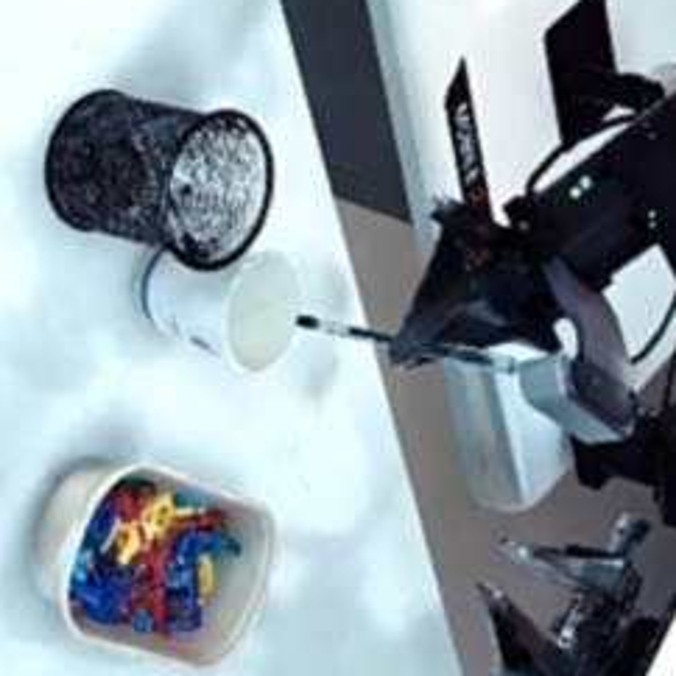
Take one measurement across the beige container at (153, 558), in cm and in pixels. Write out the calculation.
Real size ≈ 11.0 cm
Opposite edges: (118, 650), (186, 474)
Size in the image = √((186 - 118)² + (650 - 474)²) = 189 px
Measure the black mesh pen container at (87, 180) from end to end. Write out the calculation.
Real size ≈ 12.9 cm
Opposite edges: (50, 135), (270, 208)
Size in the image = √((270 - 50)² + (208 - 135)²) = 232 px
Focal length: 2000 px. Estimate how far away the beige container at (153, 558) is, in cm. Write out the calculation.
Distance from the camera = focal length × real size / size in the image = 2000 × 11.0 / 189 = 116.4 cm
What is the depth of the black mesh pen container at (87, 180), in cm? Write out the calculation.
Distance from the camera = focal length × real size / size in the image = 2000 × 12.9 / 232 = 111.2 cm
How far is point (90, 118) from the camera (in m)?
1.104
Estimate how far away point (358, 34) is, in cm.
164.3
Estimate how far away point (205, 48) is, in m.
1.195
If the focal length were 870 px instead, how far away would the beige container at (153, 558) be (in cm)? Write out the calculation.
Distance from the camera = focal length × real size / size in the image = 870 × 11.0 / 189 = 50.6 cm
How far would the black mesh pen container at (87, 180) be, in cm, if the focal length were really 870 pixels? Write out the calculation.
Distance from the camera = focal length × real size / size in the image = 870 × 12.9 / 232 = 48.4 cm
